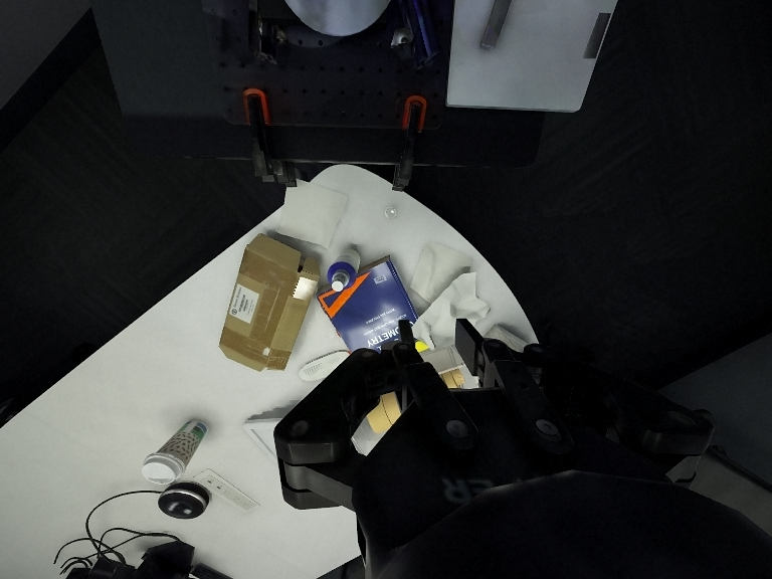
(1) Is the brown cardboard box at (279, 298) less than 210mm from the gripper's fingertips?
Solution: no
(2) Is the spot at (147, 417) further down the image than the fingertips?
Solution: Yes.
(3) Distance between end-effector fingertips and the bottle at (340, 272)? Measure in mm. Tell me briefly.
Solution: Measured from the fingertips, the bottle at (340, 272) is 260mm away.
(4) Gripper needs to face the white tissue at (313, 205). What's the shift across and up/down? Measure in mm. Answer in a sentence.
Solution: Relative to where the gripper currently aims, the white tissue at (313, 205) lies 180mm left and 106mm up.
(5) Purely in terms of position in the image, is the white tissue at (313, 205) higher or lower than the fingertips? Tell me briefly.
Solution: In the image, the white tissue at (313, 205) appears higher than the fingertips.
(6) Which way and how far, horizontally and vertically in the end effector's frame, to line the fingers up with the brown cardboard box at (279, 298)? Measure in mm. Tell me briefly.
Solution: Go 249mm left and 80mm down.
